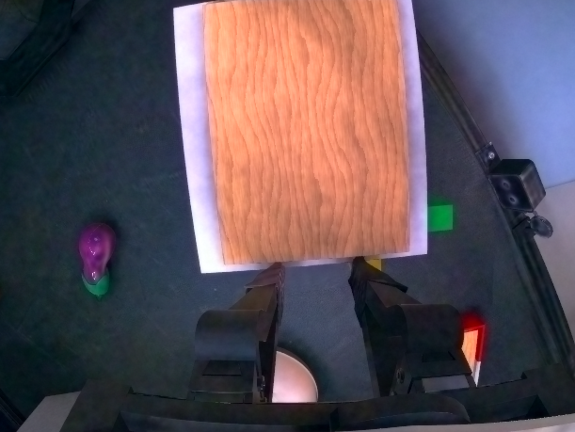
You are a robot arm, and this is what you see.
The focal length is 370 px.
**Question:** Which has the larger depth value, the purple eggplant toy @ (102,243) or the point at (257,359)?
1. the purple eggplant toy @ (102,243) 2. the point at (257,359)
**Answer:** 1

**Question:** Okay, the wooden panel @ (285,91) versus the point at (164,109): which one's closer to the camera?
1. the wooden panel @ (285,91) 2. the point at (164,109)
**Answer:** 1

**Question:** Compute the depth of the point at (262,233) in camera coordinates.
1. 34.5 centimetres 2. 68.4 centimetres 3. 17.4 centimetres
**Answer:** 3

